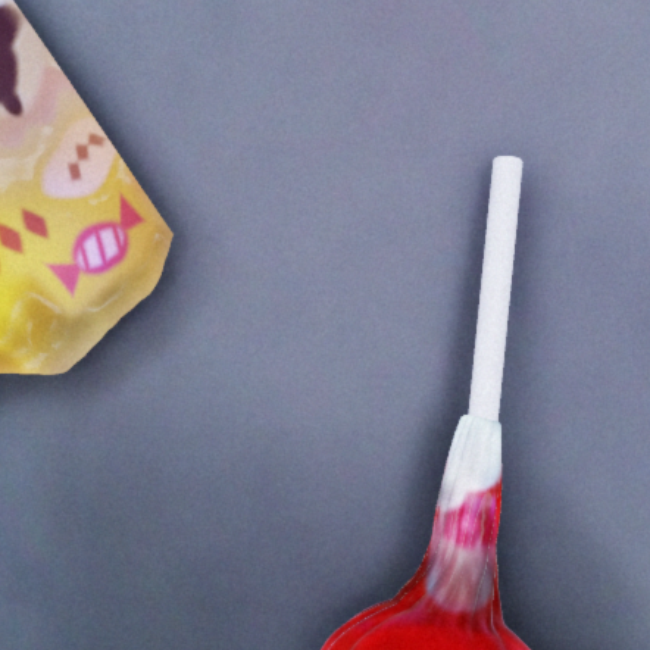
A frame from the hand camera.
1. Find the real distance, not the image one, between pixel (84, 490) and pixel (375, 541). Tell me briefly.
It's about 3.8 centimetres.
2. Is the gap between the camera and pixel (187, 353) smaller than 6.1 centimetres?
No.
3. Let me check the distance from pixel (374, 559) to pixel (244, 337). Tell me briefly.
Roughly 3.3 centimetres in a straight line.
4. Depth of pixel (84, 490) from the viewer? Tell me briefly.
13.4 centimetres.
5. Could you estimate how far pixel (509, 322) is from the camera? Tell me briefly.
About 13.1 centimetres.
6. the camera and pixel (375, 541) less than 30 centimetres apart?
Yes.
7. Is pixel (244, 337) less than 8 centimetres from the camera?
No.
